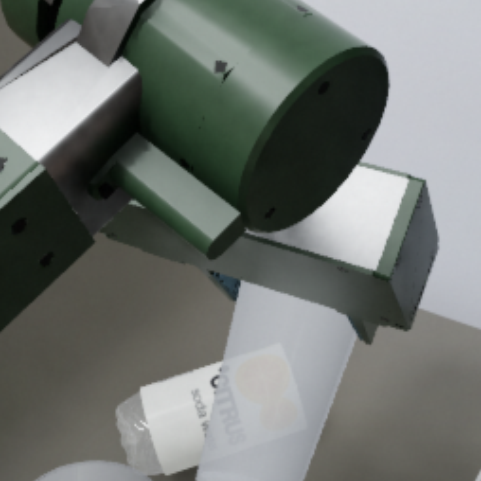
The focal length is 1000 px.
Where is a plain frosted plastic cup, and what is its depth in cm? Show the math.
Location: (258, 425)
Endpoints: (218, 384), (327, 418)
Size in pixels = sqrt((327 - 218)^2 + (418 - 384)^2) = 114 px
Physical size: about 6.0 cm
Depth = focal length * physical size / size in pixels = 1000 * 6.0 / 114 = 52.6 cm
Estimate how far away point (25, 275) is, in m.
0.245
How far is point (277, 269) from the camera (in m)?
0.412
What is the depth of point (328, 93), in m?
0.229
